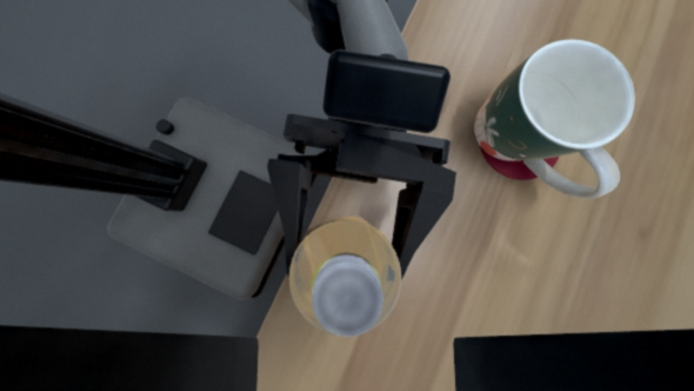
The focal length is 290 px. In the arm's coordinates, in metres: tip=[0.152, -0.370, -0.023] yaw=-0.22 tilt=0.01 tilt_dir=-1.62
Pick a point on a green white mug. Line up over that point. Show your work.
Green white mug: at (584, 75)
Where the gripper would land: (349, 312)
Gap right in the image ≈ 0.205 m
Gap up in the image ≈ 0.156 m
Image right, in the arm's axes = (cos(yaw), sin(yaw)) = (cos(-0.22), sin(-0.22)) = (0.976, -0.218)
Image up, in the arm's axes = (-sin(yaw), cos(yaw)) = (0.218, 0.976)
Move = gap right × image right + gap up × image up = 0.205 × (0.976, -0.218) + 0.156 × (0.218, 0.976) = (0.234, 0.108) m
Target = tip + move = (0.152, -0.370) + (0.234, 0.108) = (0.386, -0.262) m
Distance to move = √(0.234² + 0.108²) = 0.258 m
Lined up to begin with (within 0.02 m)? 0.258 ≥ 0.02, so no
